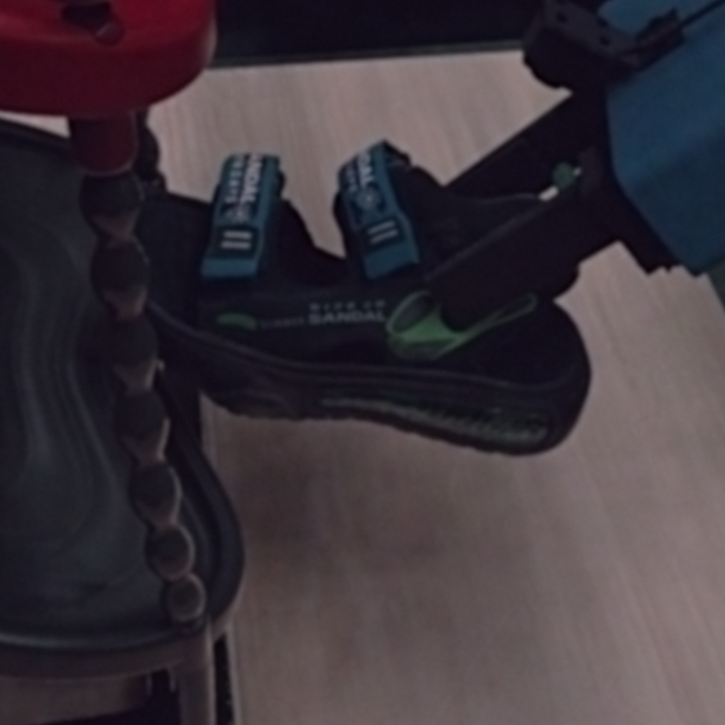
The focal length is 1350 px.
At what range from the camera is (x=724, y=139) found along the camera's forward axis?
0.380 m

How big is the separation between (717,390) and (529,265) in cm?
26.1

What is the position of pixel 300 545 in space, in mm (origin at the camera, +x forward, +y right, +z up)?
(602, -27, -82)

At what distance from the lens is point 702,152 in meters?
0.383

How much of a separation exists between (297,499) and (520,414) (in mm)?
167

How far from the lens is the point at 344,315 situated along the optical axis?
47.0 cm

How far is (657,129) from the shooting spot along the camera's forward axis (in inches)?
15.55

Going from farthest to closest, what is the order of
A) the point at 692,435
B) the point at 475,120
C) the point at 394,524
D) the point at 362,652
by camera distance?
the point at 475,120 → the point at 692,435 → the point at 394,524 → the point at 362,652

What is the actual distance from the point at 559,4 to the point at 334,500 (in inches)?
10.50

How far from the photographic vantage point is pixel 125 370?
35.5cm

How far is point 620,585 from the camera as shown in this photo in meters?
0.588

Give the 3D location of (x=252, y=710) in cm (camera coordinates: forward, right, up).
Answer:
(54.1, -4.4, -14.0)

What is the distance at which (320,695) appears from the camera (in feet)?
1.793

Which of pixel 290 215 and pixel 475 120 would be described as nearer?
pixel 290 215

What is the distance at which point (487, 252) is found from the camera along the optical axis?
17.73 inches

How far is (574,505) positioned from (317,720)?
0.532 ft

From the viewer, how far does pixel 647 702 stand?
1.788 ft

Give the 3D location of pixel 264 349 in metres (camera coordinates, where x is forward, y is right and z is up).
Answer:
(0.474, -0.034, 0.005)

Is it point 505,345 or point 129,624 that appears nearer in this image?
point 129,624

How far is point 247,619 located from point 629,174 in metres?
0.275

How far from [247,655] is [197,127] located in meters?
0.389

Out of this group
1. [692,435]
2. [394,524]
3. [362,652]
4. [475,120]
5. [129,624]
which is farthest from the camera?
[475,120]

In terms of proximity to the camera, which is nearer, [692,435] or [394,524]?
[394,524]
